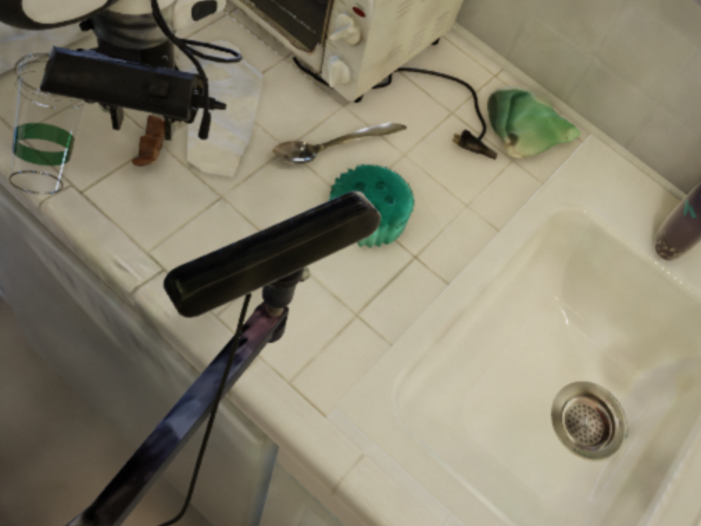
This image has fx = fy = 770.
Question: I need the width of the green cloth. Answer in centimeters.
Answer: 12.2 centimeters

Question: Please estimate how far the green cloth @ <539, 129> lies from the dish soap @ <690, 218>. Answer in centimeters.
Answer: 24.8 centimeters

